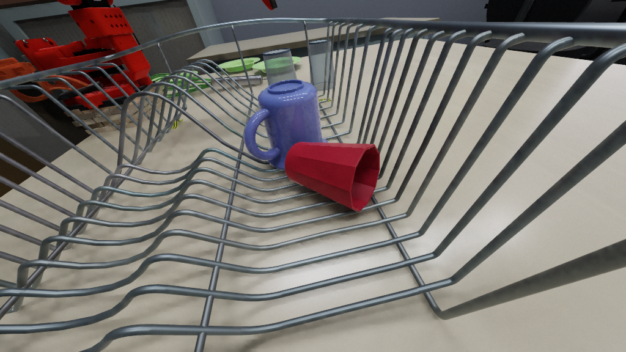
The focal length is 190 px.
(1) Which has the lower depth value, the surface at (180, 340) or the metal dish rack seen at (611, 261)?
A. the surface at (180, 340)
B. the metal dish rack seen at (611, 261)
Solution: B
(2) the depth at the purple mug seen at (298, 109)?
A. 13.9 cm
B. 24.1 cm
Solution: A
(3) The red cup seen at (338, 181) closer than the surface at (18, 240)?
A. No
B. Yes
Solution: B
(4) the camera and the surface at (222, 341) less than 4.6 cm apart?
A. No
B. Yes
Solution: A
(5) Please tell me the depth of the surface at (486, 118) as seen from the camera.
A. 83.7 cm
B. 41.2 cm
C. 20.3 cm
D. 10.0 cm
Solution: C
